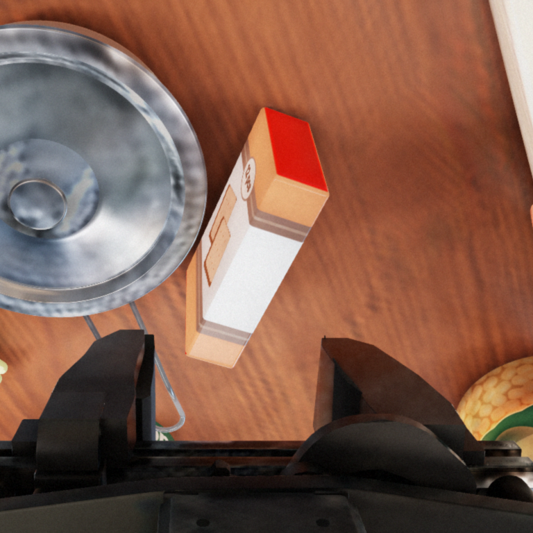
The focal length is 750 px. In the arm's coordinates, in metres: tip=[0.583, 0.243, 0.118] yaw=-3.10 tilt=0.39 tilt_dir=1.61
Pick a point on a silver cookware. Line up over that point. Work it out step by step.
Silver cookware: pixel (35, 162)
Going straight down, the gripper lands at: (222, 171)
Gap right in the image: about -0.057 m
Gap up in the image: about 0.019 m
Image right, in the arm's axes = (cos(yaw), sin(yaw)) = (cos(-3.10), sin(-3.10)) = (-0.999, -0.042)
Image up, in the arm's axes = (-sin(yaw), cos(yaw)) = (0.042, -0.999)
Move = gap right * image right + gap up * image up = -0.057 * (-0.999, -0.042) + 0.019 * (0.042, -0.999) = (0.058, -0.017) m
Goal = tip + move = (0.583, 0.243) + (0.058, -0.017) = (0.641, 0.226) m
Length of the move = sqrt(0.058^2 + (-0.017)^2) = 0.060 m
Lined up before moving (within 0.02 m)? 0.060 >= 0.02, so no
